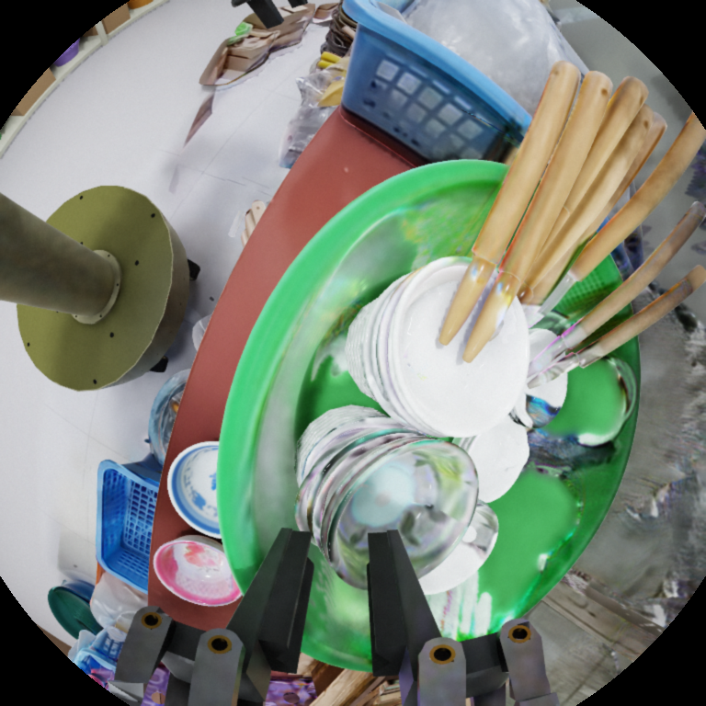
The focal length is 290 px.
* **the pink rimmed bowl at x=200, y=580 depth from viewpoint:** 19 centimetres
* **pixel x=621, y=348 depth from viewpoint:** 18 centimetres
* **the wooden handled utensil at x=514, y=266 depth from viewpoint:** 13 centimetres
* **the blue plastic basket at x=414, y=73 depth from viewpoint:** 15 centimetres
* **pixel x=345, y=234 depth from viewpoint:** 9 centimetres
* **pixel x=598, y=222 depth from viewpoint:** 12 centimetres
